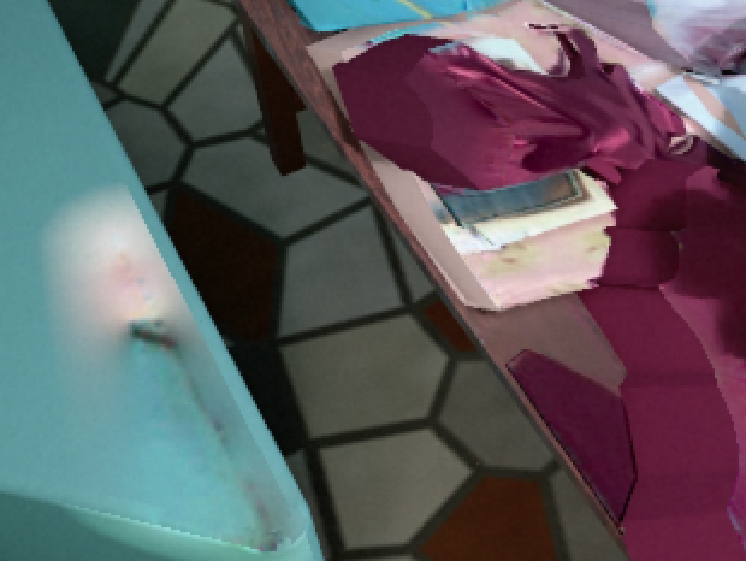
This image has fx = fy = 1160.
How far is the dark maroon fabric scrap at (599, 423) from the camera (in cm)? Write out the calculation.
True size ≈ 7.7 cm
Opposite edges: (563, 448), (625, 406)
Size in pixels = √((625 - 563)² + (448 - 406)²) = 75 px
Depth = focal length · true size / size in pixels = 1160 · 7.7 / 75 = 119.1 cm
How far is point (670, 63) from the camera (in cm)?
138.5
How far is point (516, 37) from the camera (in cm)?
140.8
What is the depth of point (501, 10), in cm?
143.1
